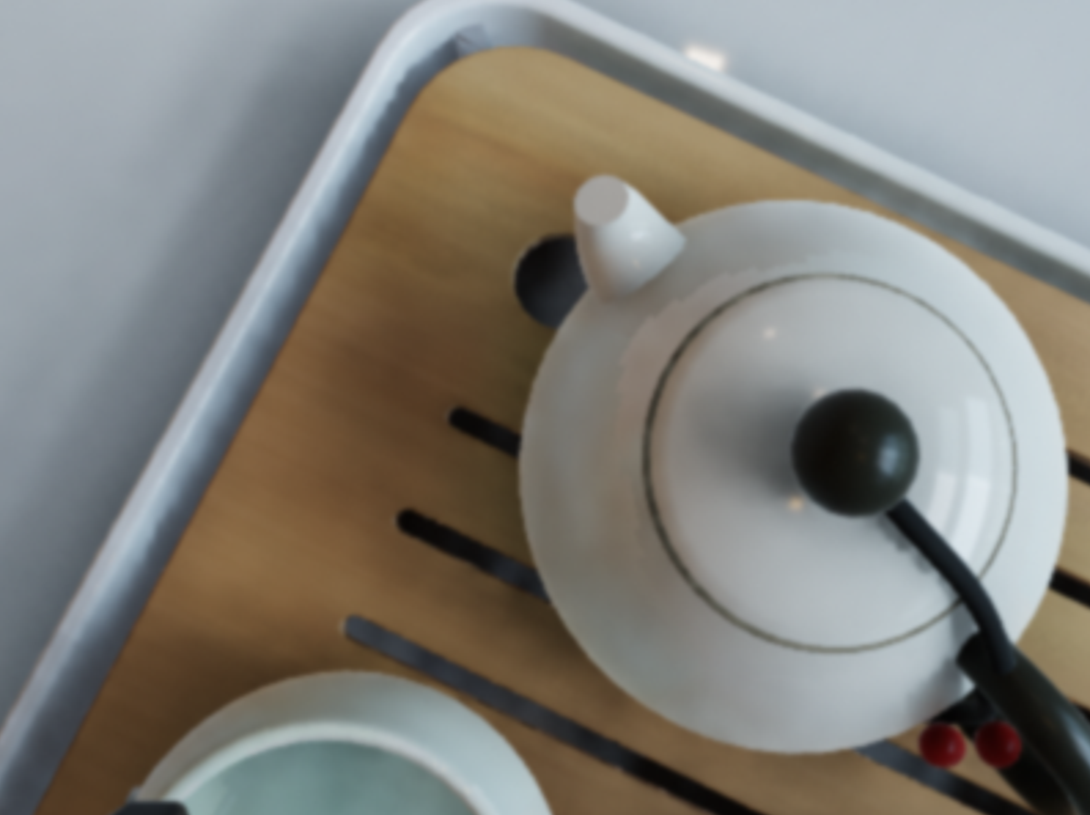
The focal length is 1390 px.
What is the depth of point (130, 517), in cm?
22.9
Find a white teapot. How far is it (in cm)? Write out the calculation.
Position in the image: (778, 712)
Opposite edges: (787, 751), (936, 244)
Size in pixels = sqrt((936 - 787)^2 + (751 - 244)^2) = 528 px
True size ≈ 7.4 cm
Distance = focal length * true size / size in pixels = 1390 * 7.4 / 528 = 19.5 cm
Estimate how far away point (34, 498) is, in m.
0.253
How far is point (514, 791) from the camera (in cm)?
19.4
